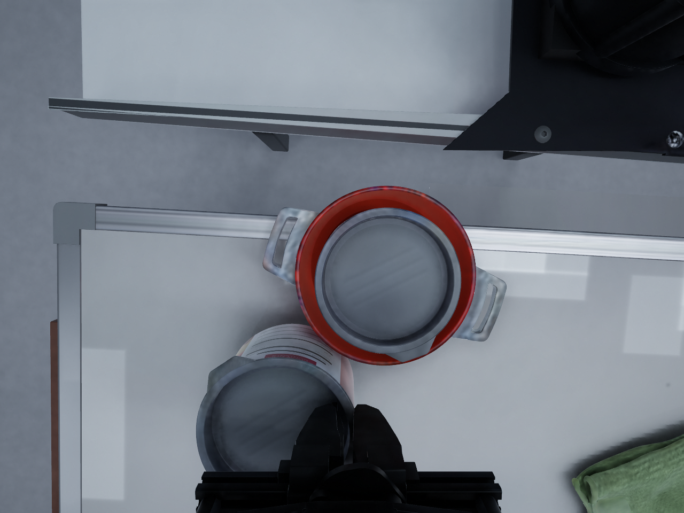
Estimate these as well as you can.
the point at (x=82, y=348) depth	27.3 cm
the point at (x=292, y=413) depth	20.0 cm
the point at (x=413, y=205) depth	25.1 cm
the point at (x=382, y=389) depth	27.8 cm
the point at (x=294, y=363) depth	18.8 cm
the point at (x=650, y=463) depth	26.5 cm
